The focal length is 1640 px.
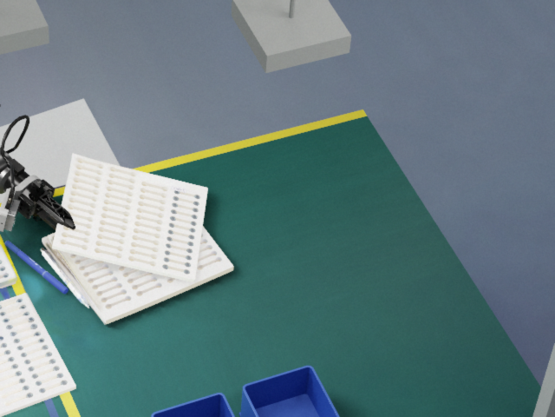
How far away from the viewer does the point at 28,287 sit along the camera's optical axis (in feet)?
9.01

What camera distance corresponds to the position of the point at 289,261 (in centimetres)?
282.0

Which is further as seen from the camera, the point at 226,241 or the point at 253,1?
the point at 226,241

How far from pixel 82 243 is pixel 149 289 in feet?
0.44

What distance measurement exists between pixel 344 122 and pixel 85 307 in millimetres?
642

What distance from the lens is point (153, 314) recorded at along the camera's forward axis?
2.72 meters

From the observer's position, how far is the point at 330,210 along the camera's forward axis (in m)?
2.91

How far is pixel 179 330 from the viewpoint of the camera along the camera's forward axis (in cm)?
270.5

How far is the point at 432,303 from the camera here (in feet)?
9.11

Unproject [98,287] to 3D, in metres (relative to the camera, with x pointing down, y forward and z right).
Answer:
(0.132, 2.727, -0.297)

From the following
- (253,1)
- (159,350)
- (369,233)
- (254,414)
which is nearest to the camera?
(253,1)

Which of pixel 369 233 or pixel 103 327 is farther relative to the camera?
pixel 369 233

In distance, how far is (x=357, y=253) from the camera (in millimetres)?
2843

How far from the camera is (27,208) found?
2.74 metres

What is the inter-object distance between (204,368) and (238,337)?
85 mm

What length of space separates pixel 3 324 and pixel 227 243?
413mm

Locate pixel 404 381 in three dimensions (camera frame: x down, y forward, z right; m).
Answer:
(0.280, 2.661, 0.206)
